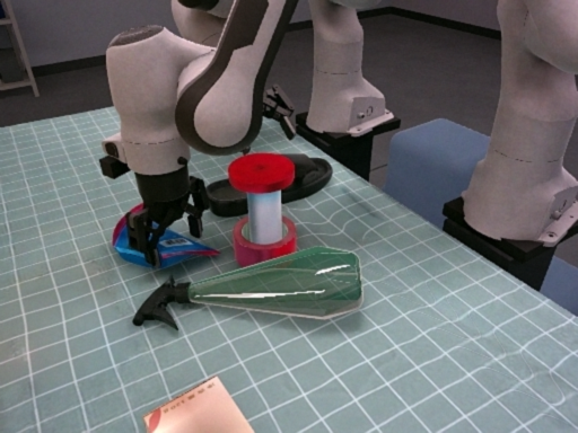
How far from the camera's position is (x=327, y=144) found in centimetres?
113.0

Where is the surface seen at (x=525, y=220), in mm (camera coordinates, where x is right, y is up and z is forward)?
(379, -6, 766)

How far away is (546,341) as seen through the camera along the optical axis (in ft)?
2.080

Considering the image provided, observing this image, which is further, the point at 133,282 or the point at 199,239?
the point at 199,239

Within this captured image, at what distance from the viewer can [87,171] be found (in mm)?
1028

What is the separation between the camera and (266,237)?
0.743 metres

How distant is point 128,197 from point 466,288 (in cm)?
64.0

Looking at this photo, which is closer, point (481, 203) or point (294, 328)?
point (294, 328)

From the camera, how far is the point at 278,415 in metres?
0.548

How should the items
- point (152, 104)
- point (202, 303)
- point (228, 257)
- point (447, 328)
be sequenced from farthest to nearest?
point (228, 257) > point (202, 303) > point (447, 328) > point (152, 104)

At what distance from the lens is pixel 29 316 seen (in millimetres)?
680

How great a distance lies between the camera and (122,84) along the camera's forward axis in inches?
22.79

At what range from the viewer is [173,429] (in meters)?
0.486

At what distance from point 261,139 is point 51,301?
616mm

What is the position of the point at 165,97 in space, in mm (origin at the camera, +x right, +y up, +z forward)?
(-155, 149, 599)

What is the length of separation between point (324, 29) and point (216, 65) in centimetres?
59.4

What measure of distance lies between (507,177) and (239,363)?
0.494 metres
